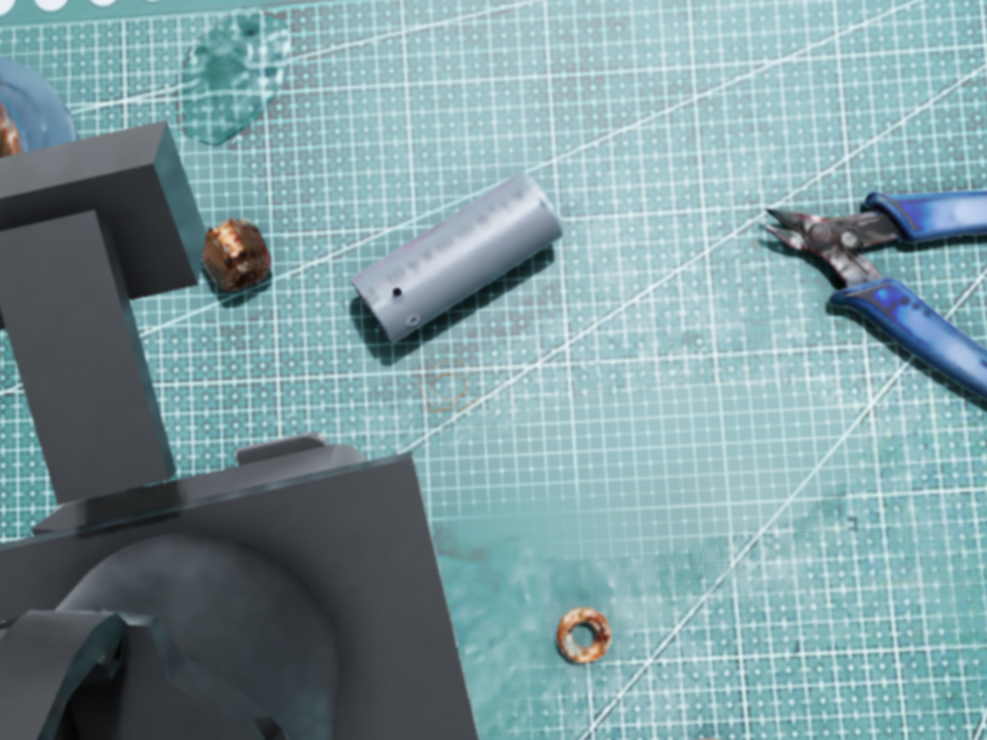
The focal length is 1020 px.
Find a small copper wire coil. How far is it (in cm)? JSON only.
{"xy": [600, 625], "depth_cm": 32.7}
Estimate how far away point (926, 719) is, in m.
0.33
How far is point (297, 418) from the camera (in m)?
0.35
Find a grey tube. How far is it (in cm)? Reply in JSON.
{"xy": [495, 234], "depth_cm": 32.3}
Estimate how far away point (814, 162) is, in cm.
34.8
